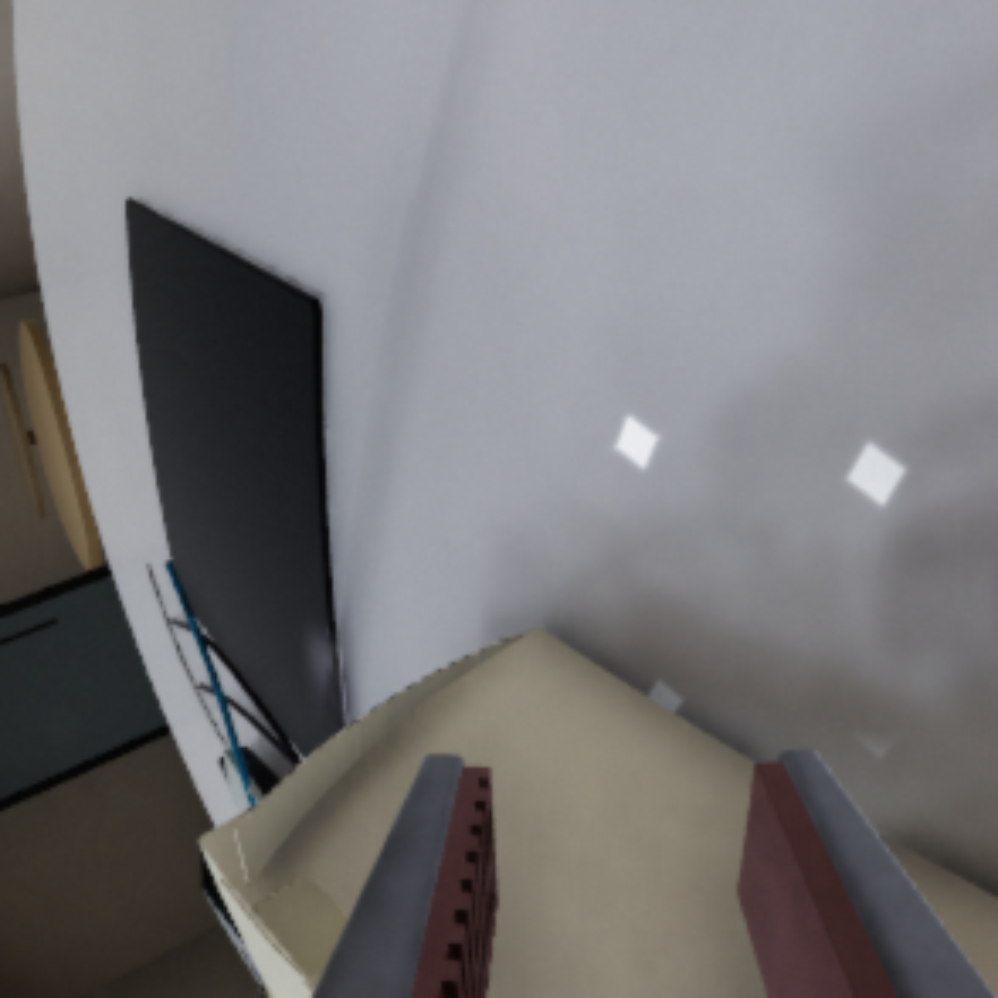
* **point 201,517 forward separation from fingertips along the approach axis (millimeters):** 233
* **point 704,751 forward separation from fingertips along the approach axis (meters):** 0.051
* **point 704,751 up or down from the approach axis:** down
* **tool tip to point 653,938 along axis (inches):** 0.5
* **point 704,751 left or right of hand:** right
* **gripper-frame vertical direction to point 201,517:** down
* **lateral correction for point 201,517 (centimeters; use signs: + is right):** -16.4
